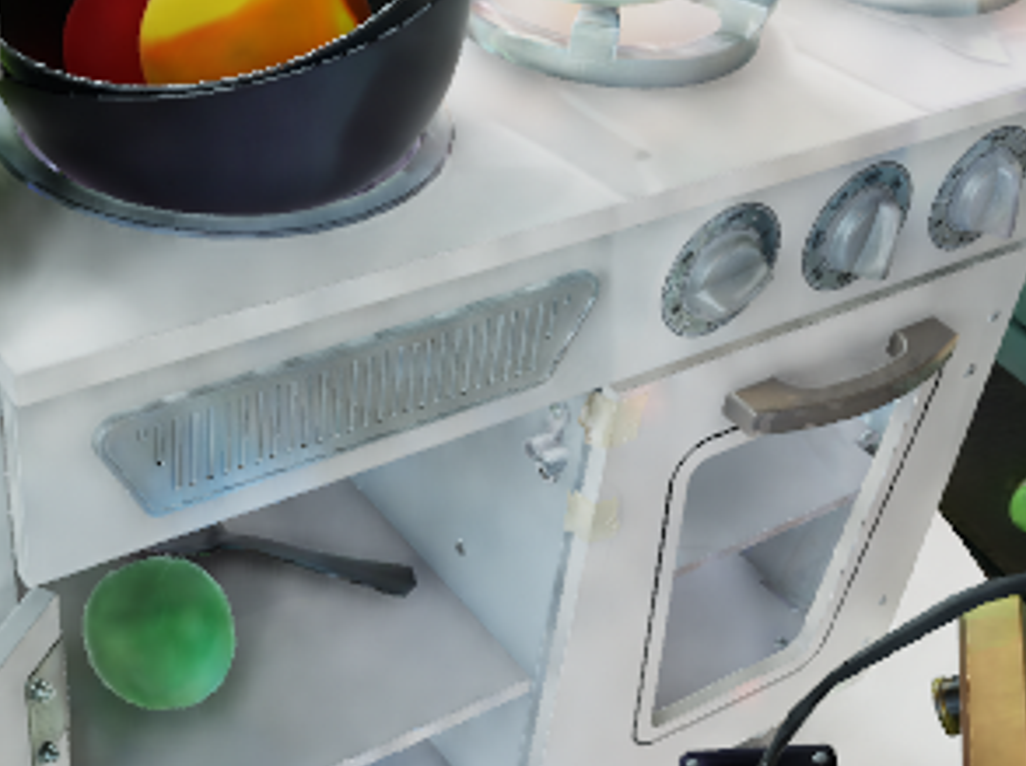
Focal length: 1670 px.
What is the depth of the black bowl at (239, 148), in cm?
54.3
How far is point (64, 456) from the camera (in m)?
0.503
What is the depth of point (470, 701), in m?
0.748
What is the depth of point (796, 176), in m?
0.624
